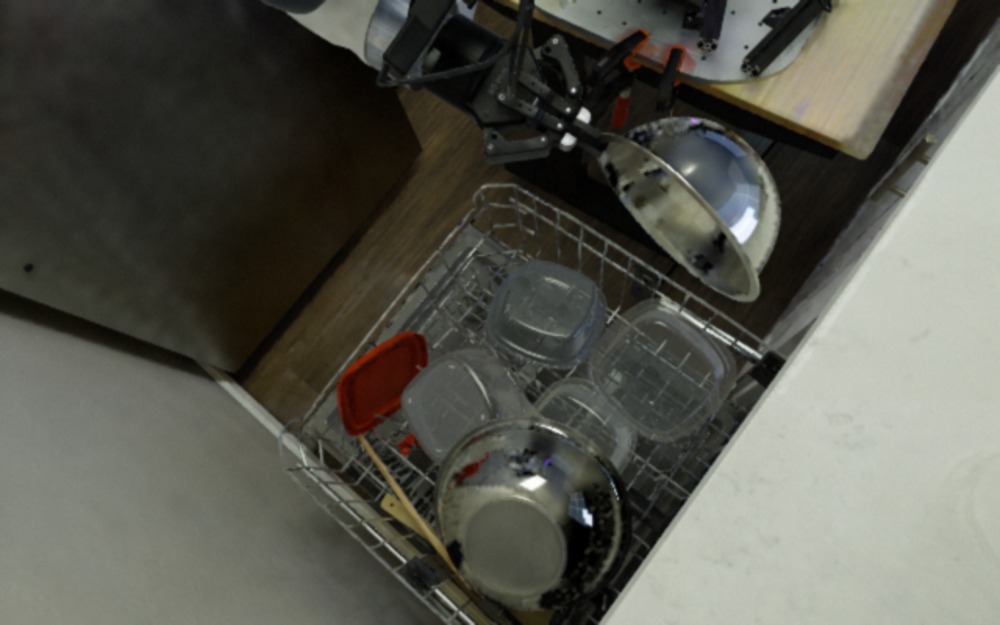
Measured side to side, is the clear container at pixel (x=646, y=369) larger than 40 cm? No.
Which of the clear container at pixel (x=646, y=369) and the silver bowl at pixel (x=705, y=177) is the camera farther from? clear container
